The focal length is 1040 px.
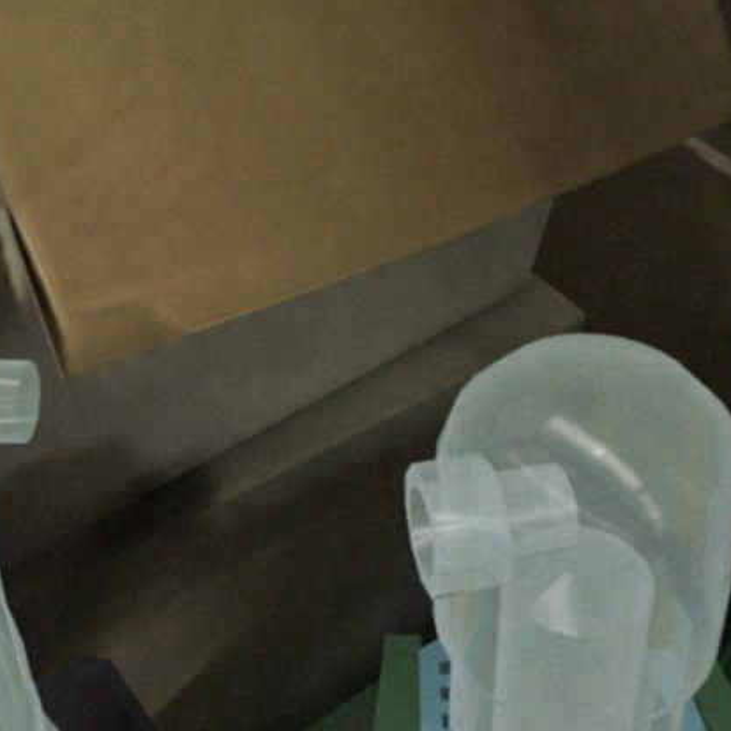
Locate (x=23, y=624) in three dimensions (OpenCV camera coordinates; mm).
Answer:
(-199, 150, 629)

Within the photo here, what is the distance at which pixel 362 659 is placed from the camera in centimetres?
103.3

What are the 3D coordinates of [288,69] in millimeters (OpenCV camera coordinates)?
(-35, -135, 468)

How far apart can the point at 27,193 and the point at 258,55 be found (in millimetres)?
124

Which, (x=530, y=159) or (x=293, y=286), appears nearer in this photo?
(x=293, y=286)

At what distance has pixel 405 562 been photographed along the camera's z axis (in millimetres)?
958

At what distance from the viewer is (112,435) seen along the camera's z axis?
0.624 meters

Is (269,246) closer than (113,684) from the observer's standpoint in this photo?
Yes

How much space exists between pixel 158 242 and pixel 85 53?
80 millimetres

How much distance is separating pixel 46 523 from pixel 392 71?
334mm

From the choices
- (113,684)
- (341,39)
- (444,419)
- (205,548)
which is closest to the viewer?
(341,39)

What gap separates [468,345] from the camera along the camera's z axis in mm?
840

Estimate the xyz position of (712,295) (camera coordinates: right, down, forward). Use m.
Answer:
(0.433, -0.087, 1.276)

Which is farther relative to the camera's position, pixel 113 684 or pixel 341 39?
pixel 113 684

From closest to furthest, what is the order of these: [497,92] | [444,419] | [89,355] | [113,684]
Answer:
[89,355], [497,92], [113,684], [444,419]

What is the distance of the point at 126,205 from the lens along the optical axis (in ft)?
1.381

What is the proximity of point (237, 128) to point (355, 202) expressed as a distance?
0.066 meters

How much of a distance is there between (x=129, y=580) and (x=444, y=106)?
361mm

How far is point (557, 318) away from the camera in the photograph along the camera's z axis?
0.884 meters

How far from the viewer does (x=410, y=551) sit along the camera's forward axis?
0.951 m

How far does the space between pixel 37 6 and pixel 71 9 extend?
13 mm

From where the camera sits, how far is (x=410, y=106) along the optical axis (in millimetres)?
507

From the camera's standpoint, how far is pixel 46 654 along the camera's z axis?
0.664 m
